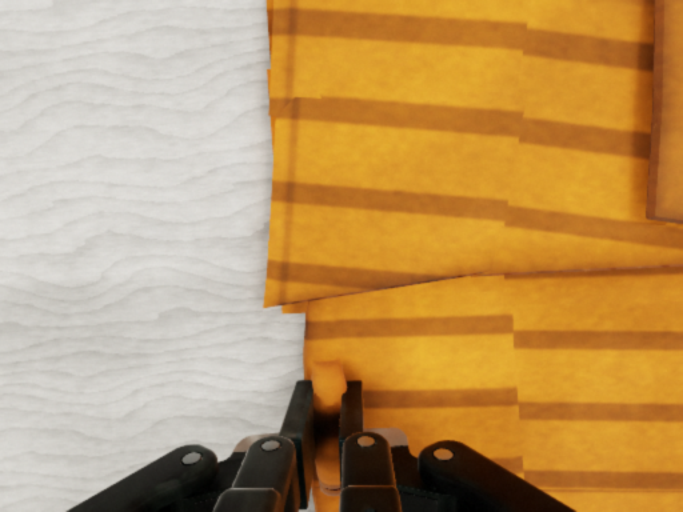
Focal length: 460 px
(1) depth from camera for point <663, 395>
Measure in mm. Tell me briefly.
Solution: About 157 mm.
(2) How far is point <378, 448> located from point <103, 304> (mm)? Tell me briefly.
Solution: It comes to 112 mm.
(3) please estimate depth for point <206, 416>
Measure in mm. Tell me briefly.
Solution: It's roughly 169 mm from the lens.
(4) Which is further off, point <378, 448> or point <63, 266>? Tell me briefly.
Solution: Point <63, 266> is further.
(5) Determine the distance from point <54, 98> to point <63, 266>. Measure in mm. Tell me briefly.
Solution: Somewhere around 57 mm.
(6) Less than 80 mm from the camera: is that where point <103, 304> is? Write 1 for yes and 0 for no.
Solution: 0
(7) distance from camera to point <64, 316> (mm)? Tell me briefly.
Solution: Roughly 165 mm.
